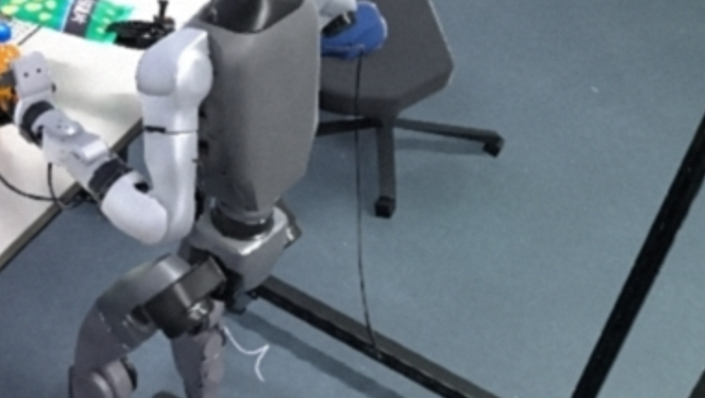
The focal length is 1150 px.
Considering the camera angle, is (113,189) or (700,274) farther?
(700,274)

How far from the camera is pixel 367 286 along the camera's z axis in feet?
8.793

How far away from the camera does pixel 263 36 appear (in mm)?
1457

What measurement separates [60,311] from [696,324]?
1465 mm

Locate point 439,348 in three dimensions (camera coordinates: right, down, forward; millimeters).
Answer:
(189, 330, 2573)

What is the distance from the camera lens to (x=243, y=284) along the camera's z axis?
1.700m

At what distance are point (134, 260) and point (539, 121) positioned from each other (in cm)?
128.4

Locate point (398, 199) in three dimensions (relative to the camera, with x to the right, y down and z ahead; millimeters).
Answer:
(115, 0, 2936)

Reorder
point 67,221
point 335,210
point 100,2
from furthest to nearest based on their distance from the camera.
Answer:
point 335,210
point 67,221
point 100,2

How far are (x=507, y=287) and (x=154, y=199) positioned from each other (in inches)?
58.09

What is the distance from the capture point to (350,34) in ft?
8.232

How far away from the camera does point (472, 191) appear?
301.1 centimetres

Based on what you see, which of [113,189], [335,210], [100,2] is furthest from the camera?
[335,210]

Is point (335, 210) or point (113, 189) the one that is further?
point (335, 210)

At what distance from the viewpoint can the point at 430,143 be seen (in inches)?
123.44

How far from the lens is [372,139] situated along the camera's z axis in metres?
3.104

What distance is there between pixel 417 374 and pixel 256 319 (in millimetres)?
390

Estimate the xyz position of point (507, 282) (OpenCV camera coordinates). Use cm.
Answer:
(36.4, 19.6, 277.6)

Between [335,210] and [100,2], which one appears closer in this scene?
[100,2]

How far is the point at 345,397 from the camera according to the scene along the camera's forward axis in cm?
241.9

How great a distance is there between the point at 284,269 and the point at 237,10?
4.221ft

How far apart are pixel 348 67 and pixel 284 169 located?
3.104 ft

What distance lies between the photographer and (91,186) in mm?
1472
